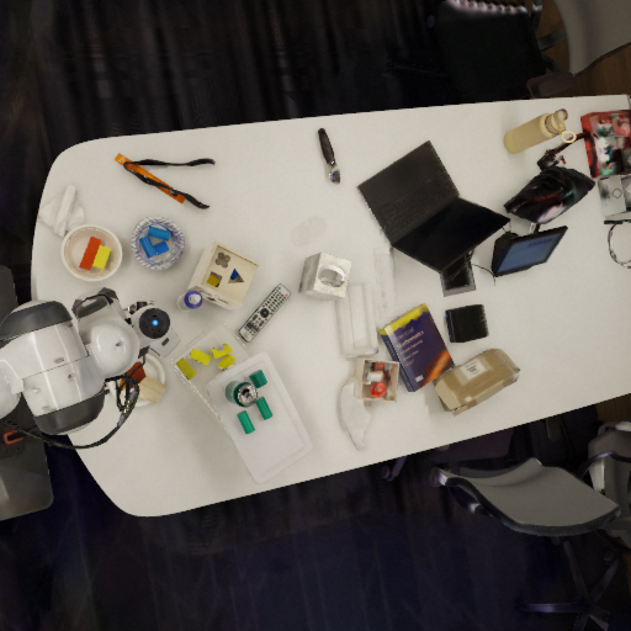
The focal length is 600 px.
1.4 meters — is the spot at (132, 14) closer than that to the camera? Nope
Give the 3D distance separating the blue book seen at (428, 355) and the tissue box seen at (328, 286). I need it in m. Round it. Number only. 0.5
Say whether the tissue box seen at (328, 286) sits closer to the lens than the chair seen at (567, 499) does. Yep
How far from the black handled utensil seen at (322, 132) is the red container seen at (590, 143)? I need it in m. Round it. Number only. 1.1
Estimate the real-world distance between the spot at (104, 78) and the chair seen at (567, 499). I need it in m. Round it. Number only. 2.4
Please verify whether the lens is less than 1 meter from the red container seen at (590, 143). Nope
